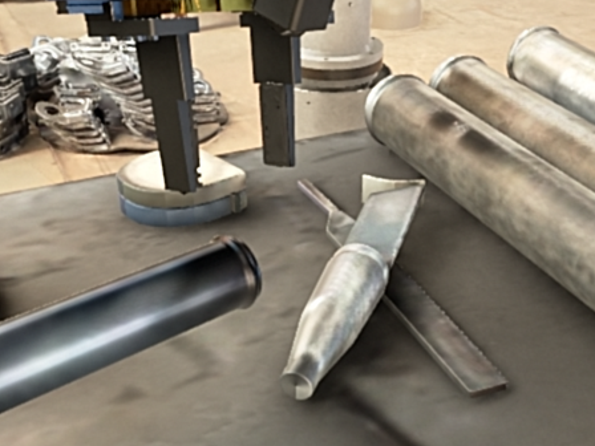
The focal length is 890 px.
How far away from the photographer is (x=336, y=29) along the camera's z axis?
1.08 meters

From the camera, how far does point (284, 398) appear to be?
42.7 cm

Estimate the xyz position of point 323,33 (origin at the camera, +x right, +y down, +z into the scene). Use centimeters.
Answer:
(3.2, -22.1, 108.3)

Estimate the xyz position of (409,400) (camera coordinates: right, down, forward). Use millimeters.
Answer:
(55, 86, 426)

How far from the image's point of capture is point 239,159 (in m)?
0.67

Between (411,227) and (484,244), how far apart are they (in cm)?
4.9

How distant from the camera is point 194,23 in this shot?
1.166 ft

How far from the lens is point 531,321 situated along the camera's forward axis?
486 mm

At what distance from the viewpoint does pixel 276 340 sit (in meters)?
0.47

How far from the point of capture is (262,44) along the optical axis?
0.42 m

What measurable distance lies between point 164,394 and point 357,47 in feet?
2.45

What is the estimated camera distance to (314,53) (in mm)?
1095
